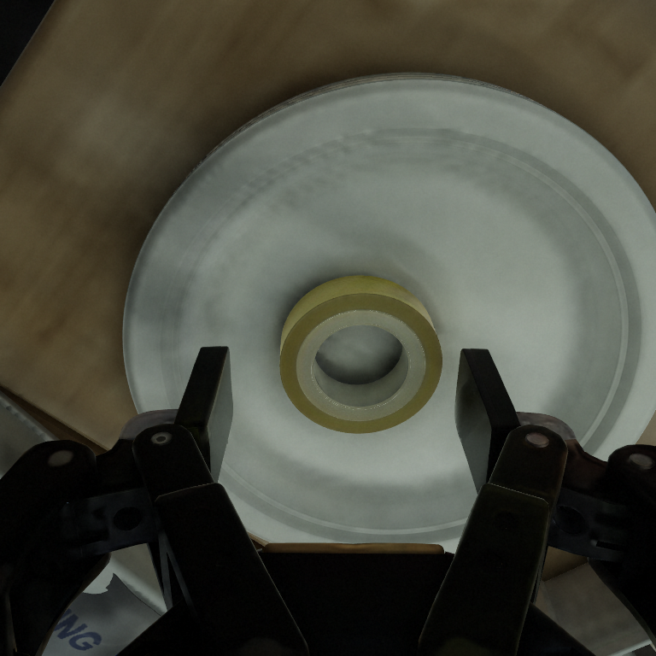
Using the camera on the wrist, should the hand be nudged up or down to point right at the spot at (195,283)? Direction: up.
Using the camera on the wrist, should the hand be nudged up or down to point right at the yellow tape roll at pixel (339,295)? Direction: up.
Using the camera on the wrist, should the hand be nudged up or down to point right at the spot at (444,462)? Direction: down.
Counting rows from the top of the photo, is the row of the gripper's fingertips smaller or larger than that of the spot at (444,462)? The row number is smaller for the gripper's fingertips.
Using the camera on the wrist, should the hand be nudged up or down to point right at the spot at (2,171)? Direction: up.
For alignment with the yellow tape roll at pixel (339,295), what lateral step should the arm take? That's 1 mm left.
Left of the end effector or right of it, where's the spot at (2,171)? For the spot at (2,171), it's left.
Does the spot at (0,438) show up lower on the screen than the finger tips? Yes.
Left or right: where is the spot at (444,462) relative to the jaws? From what I can see, right.
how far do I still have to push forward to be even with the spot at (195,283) About 10 mm along the axis.
